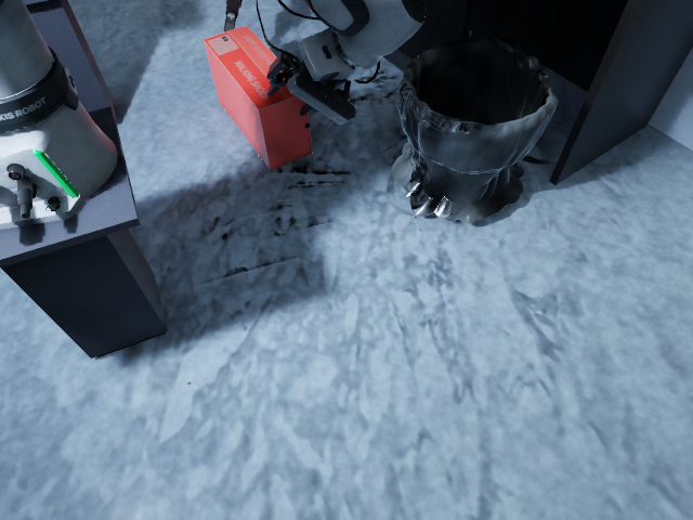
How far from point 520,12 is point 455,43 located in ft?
0.979

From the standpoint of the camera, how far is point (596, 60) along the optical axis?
3.989 ft

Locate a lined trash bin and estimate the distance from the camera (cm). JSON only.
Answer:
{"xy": [450, 95], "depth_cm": 104.7}

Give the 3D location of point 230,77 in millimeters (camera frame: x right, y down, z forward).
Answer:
(-247, -387, 1074)

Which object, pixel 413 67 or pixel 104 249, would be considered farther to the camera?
pixel 413 67

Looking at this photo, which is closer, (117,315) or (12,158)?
(12,158)

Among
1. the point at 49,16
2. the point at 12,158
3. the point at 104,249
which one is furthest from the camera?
the point at 49,16

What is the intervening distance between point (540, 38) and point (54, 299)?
1.218 meters

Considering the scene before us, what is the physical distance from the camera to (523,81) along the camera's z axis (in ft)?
3.137

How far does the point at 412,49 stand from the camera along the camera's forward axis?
1.227 metres

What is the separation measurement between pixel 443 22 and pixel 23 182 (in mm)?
891

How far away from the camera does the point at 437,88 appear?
1018 mm

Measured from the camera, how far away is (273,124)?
103.4 centimetres

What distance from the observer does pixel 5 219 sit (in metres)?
0.589

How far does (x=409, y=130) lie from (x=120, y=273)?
1.748 feet

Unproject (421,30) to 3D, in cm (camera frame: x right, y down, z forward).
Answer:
(17.3, -52.7, 116.7)

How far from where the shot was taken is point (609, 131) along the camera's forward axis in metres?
1.068

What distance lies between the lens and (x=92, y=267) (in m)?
0.697
